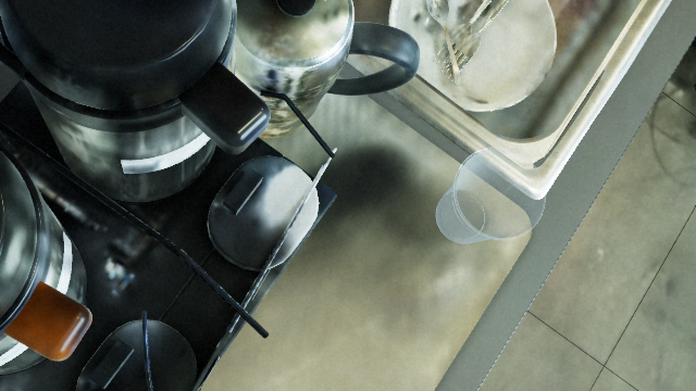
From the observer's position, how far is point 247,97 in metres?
0.574

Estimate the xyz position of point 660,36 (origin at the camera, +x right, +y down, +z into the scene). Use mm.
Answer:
(364, -185, 1039)

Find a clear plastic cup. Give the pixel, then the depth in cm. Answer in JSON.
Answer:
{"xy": [488, 175], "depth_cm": 90.0}

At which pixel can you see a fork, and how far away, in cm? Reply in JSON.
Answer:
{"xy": [465, 27], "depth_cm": 111.3}

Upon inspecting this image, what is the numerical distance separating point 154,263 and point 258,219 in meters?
0.103

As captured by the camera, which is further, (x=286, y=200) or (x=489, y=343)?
(x=489, y=343)

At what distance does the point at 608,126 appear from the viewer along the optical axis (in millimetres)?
1002

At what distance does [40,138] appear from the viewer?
0.829 metres

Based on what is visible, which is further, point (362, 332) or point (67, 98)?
point (362, 332)

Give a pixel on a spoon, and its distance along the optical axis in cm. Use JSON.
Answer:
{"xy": [436, 11], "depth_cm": 112.7}

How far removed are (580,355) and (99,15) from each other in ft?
4.991

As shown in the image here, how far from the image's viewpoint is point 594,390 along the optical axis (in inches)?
71.94

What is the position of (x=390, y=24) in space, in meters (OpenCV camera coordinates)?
(0.052, -0.207, 1.078)

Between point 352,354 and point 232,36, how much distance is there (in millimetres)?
411

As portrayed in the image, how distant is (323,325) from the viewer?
0.893 meters

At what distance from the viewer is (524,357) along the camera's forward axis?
5.956ft

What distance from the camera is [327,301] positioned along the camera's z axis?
2.948 feet

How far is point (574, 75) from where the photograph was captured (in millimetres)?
1064

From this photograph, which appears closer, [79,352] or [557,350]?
[79,352]

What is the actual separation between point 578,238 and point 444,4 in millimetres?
908
